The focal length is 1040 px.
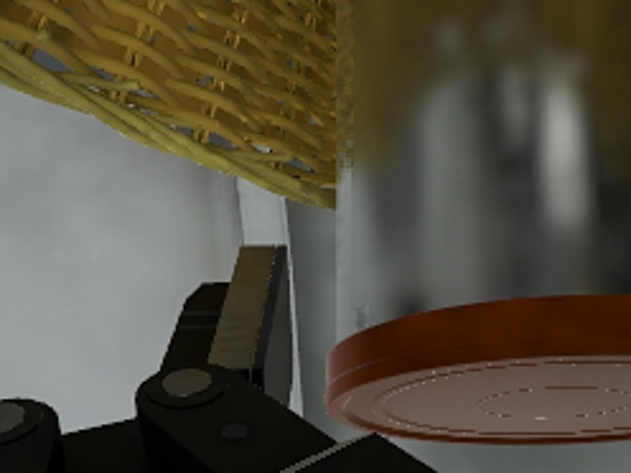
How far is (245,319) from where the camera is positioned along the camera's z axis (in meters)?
0.129

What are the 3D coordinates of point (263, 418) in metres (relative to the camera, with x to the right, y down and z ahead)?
(-0.005, 0.018, 0.104)

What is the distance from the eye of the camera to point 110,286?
26.5cm

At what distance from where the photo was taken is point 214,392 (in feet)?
0.354

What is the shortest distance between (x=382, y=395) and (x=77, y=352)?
117 mm

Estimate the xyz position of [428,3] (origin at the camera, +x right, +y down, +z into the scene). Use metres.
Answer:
(0.018, -0.037, 0.164)

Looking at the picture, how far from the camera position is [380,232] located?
0.160 meters

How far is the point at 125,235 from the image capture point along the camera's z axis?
0.271m

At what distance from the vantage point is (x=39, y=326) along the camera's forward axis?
26.1 cm

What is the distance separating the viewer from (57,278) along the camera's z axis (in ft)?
0.872

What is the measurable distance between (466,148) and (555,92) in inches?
0.60

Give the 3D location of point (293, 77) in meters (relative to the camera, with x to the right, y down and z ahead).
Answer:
(-0.006, -0.042, 0.274)

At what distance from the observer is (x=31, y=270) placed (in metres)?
0.267

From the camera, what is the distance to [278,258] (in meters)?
0.145
